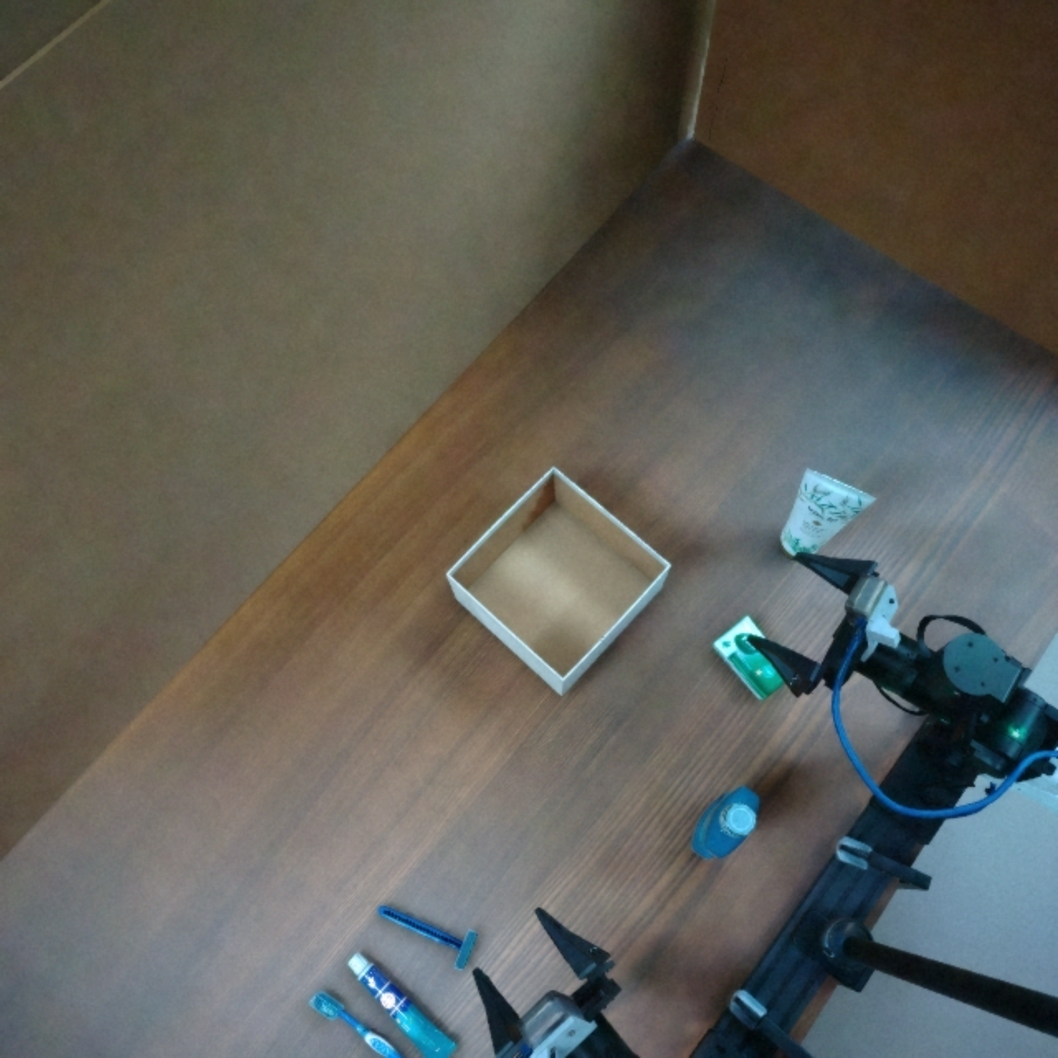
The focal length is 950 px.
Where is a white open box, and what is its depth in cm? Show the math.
Pixel: (544, 610)
Edges: (500, 639), (613, 516)
Apparent size = √((613 − 500)² + (639 − 516)²) = 167 px
Actual size ≈ 19.8 cm
Distance from the camera = focal length × actual size ÷ apparent size = 950 × 19.8 ÷ 167 = 112.6 cm
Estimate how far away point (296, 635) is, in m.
1.187
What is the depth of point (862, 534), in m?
1.205
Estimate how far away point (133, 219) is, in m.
0.678
